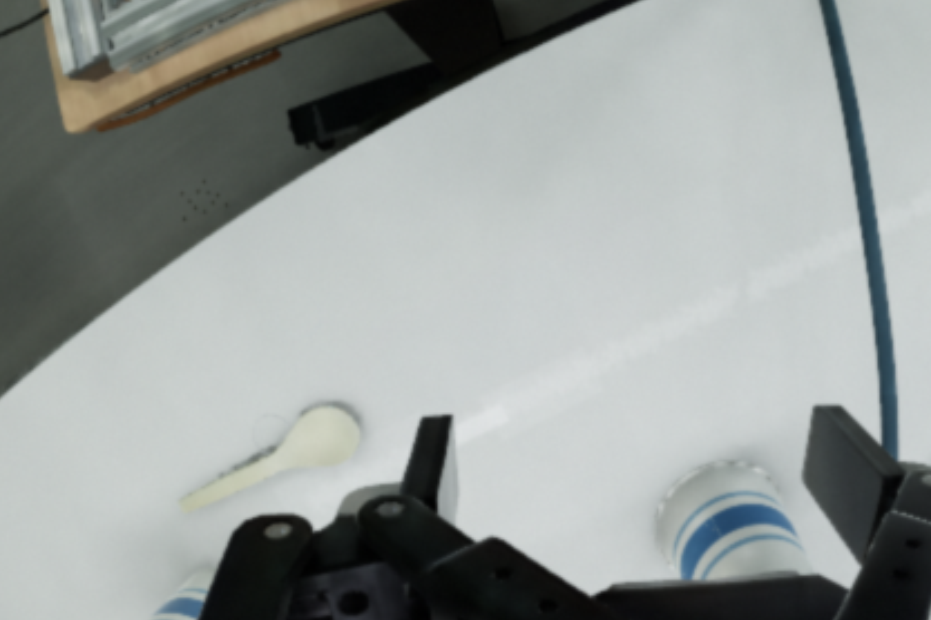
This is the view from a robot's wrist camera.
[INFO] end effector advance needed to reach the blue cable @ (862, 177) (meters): 0.135
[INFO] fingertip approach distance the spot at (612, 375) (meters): 0.218
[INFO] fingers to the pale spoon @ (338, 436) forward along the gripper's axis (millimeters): 214
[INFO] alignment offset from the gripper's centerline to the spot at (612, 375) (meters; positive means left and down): (-0.028, 0.073)
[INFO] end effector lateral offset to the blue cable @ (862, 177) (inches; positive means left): -5.0
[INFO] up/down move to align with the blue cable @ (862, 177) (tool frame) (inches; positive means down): -2.2
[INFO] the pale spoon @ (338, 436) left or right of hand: left
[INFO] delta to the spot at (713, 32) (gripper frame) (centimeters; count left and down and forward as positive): (-8.2, -12.7, 23.5)
